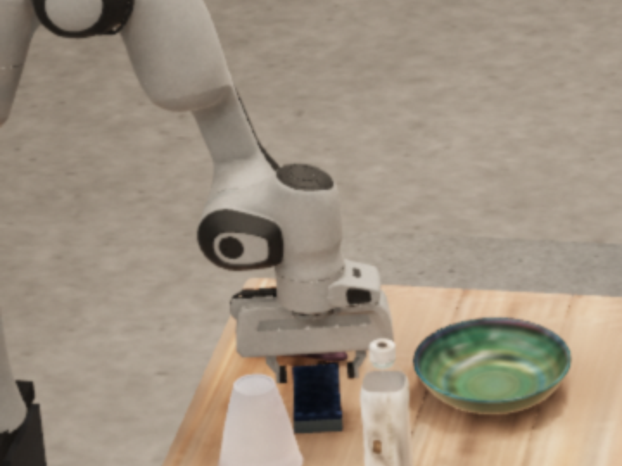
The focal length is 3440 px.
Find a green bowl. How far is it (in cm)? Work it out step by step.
Location: (477, 378)
Edge pixels: (414, 365), (569, 365)
Span in the image = 569 − 414 = 155 px
True span ≈ 20.0 cm
Distance from the camera = focal length × true span ÷ span in the image = 3440 × 20.0 ÷ 155 = 443.9 cm
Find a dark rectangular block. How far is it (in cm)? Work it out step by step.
Location: (315, 408)
Edge pixels: (293, 399), (340, 398)
Span in the image = √((340 − 293)² + (399 − 398)²) = 47 px
True span ≈ 5.9 cm
Distance from the camera = focal length × true span ÷ span in the image = 3440 × 5.9 ÷ 47 = 431.8 cm
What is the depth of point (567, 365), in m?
4.427
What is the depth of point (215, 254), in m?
4.282
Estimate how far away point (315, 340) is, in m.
4.372
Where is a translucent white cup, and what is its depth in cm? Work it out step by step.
Location: (260, 439)
Edge pixels: (224, 429), (291, 429)
Span in the image = 291 − 224 = 67 px
True span ≈ 8.4 cm
Distance from the camera = focal length × true span ÷ span in the image = 3440 × 8.4 ÷ 67 = 431.3 cm
